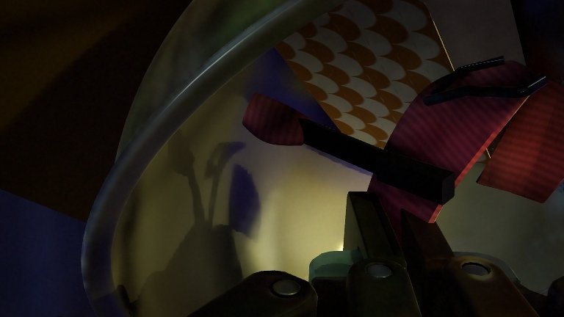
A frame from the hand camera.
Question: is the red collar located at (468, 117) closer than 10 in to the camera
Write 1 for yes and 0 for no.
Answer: 1

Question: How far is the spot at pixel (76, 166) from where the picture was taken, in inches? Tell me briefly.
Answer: Maybe 9.2 in.

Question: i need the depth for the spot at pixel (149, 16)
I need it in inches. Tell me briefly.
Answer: Maybe 7.5 in.

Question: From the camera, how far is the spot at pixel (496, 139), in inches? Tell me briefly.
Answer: Estimated at 9.9 in.

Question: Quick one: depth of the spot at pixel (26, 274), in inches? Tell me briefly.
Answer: It's 30.6 in away.

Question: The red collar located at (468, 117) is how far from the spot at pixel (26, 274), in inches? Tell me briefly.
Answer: approx 28.8 in

